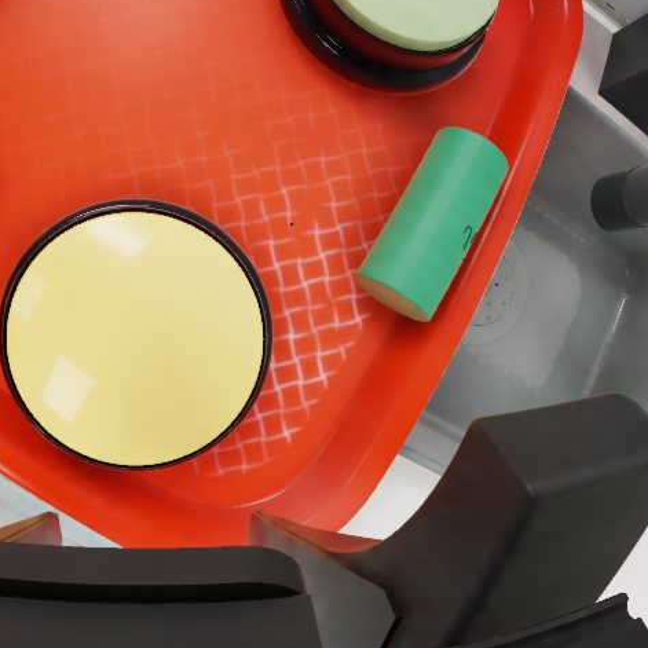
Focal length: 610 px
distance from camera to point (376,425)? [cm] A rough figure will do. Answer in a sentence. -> The depth of point (376,425) is 21 cm.
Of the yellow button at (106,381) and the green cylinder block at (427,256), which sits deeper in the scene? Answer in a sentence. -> Looking at the yellow button at (106,381) and the green cylinder block at (427,256), the one further back is the green cylinder block.
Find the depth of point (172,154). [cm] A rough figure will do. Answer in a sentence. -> The estimated depth of point (172,154) from the camera is 19 cm.
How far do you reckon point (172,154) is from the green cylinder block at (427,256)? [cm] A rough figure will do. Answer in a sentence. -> The green cylinder block at (427,256) lies at a distance from point (172,154) of about 9 cm.
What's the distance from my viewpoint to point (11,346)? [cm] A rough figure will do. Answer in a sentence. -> The camera sees point (11,346) at a depth of 15 cm.
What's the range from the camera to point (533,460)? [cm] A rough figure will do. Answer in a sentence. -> In camera coordinates, point (533,460) has a depth of 5 cm.
